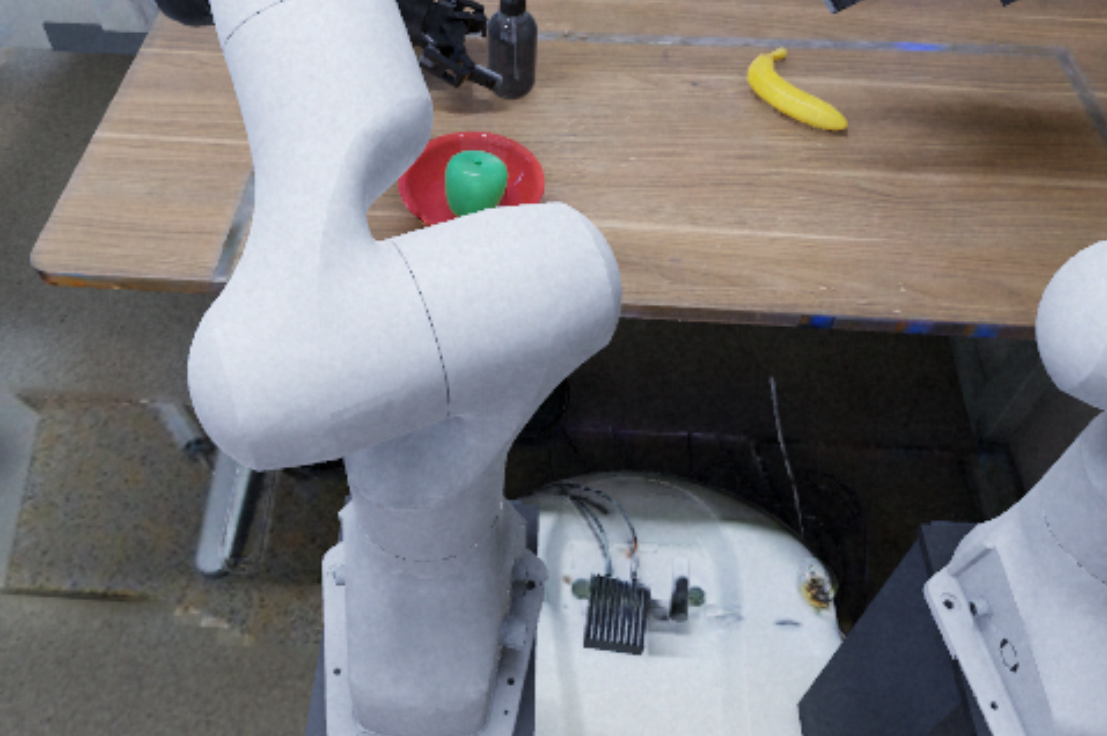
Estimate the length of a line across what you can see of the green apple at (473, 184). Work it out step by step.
Actual size ≈ 6.8 cm
Edge pixels: (444, 184), (507, 184)
Size in the image = 507 - 444 = 63 px
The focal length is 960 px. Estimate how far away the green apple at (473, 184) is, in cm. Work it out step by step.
Distance from the camera = focal length × actual size / size in the image = 960 × 6.8 / 63 = 103.6 cm
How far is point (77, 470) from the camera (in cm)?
182.0
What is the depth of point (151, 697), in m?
1.546
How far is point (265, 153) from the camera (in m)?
0.545
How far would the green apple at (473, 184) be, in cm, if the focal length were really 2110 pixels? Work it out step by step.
Distance from the camera = focal length × actual size / size in the image = 2110 × 6.8 / 63 = 227.7 cm
